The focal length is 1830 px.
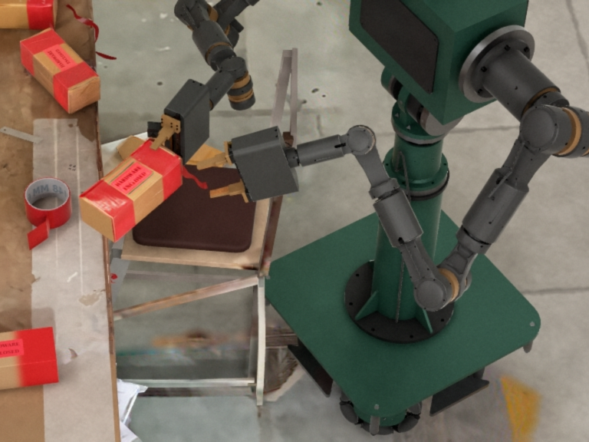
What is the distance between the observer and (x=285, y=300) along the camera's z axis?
416.4 cm

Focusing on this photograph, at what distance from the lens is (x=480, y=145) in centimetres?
486.4

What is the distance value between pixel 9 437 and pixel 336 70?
80.38 inches

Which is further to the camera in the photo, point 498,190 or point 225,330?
point 225,330

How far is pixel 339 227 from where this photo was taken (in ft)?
15.267

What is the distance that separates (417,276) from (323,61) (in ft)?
6.011

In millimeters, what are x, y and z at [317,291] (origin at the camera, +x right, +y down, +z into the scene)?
(53, 162, 4184)

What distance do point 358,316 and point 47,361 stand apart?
1.009 meters

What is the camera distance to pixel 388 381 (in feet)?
13.194

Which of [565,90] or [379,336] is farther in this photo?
[565,90]

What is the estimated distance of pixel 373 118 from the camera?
4.917m

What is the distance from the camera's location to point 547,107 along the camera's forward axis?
126.69 inches

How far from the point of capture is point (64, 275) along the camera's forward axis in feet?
11.531

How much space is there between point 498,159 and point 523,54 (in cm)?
144.0

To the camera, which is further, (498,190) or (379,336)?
(379,336)

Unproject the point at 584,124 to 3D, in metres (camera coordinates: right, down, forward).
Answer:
(0.514, -0.171, 3.254)

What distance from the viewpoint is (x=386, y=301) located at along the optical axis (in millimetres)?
4093
